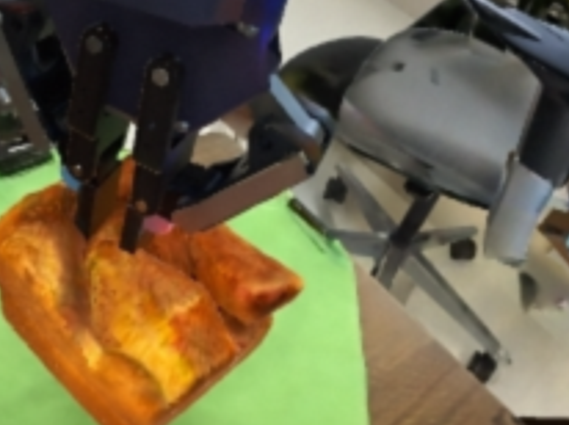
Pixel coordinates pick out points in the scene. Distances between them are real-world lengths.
<question>Judging from the image, how far is the spot at (x=487, y=285) from the spot at (x=542, y=31)?</question>
<answer>About 3.2 feet, straight-line.</answer>
<question>How far away from the viewer does the spot at (x=412, y=100) sit?</question>
<answer>3.4 feet.</answer>
<question>Report the depth value at the spot at (x=495, y=387).</question>
<answer>Approximately 4.3 feet.</answer>
<question>Taking 2 feet as the threshold, is the spot at (x=479, y=64) beyond it from the camera? Return a boolean.</question>
<answer>True</answer>
<question>So is the spot at (x=542, y=31) further from the camera than 4 feet, would you say? Return a boolean.</question>
<answer>False</answer>
<question>Please determine whether the spot at (x=481, y=40) is closer to the camera than the spot at (x=258, y=12). Return a boolean.</question>
<answer>False</answer>
<question>Say the depth of the spot at (x=487, y=285).</question>
<answer>Looks like 5.1 feet.</answer>
